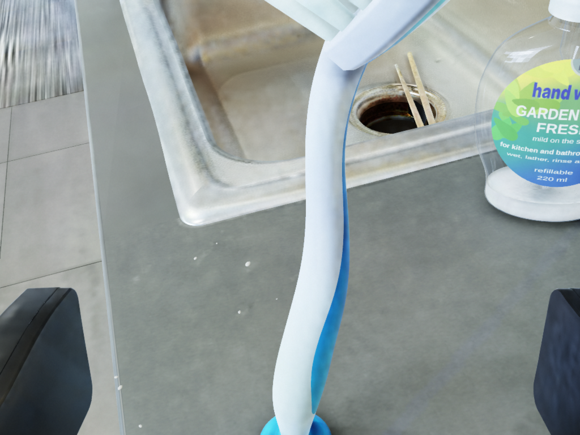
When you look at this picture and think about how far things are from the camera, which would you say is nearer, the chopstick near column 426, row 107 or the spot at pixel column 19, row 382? I'd say the spot at pixel column 19, row 382.
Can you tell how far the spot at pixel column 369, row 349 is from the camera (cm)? It's roughly 30.1 cm from the lens.
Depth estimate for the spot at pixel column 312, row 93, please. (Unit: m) The spot at pixel column 312, row 93 sits about 0.144 m away.
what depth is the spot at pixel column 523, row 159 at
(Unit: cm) Maybe 32.9 cm.
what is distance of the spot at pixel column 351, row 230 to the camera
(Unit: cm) Its depth is about 36.6 cm.
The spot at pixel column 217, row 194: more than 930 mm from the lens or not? nope
